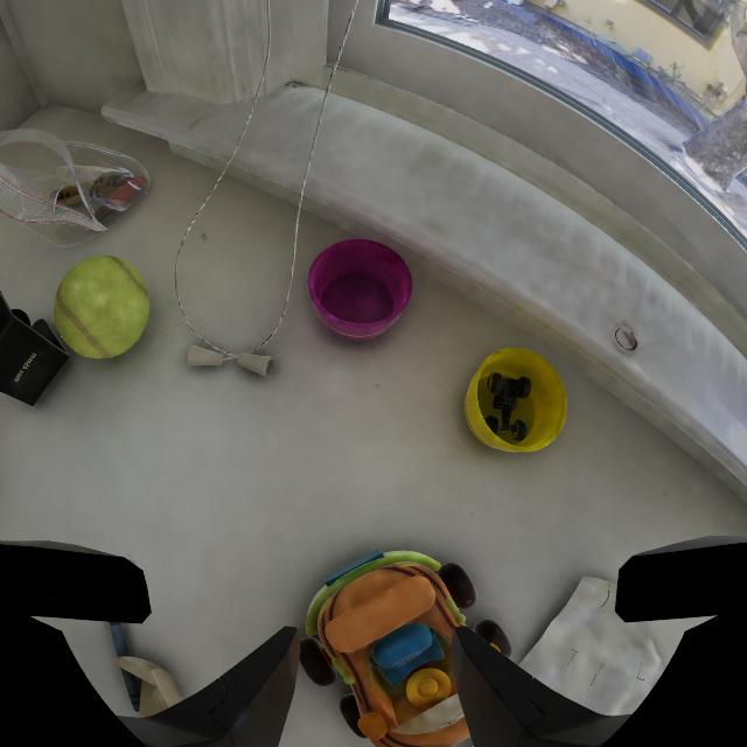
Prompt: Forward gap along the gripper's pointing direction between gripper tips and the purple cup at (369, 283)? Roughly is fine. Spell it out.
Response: Fifteen centimetres.

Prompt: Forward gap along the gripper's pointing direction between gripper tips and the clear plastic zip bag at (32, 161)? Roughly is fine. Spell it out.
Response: Eleven centimetres.

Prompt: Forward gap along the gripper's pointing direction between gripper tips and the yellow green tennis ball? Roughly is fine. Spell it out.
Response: Eight centimetres.

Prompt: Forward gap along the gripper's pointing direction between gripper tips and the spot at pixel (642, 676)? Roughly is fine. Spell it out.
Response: Six centimetres.

